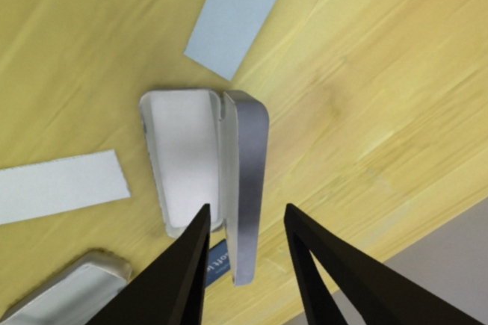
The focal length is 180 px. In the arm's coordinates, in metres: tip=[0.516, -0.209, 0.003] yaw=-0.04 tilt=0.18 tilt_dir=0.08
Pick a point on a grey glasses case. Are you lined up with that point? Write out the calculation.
Grey glasses case: pixel (234, 149)
Where the gripper would land: (244, 204)
Error right in the image: about 0.007 m, ignoring height (the point only appears left of the landing spot because of the viewpoint)
Error up in the image: about 0.007 m
Image right, in the arm's axes = (cos(yaw), sin(yaw)) = (cos(-0.04), sin(-0.04)) = (0.999, -0.040)
Image up, in the arm's axes = (-sin(yaw), cos(yaw)) = (0.040, 0.999)
Move = error right * image right + error up * image up = 0.007 * (0.999, -0.040) + 0.007 * (0.040, 0.999) = (0.007, 0.007) m
New position = tip + move = (0.516, -0.209) + (0.007, 0.007) = (0.523, -0.202) m
Length of the move = sqrt(0.007^2 + 0.007^2) = 0.010 m
Lined up (within 0.02 m)? 0.010 < 0.02, so yes
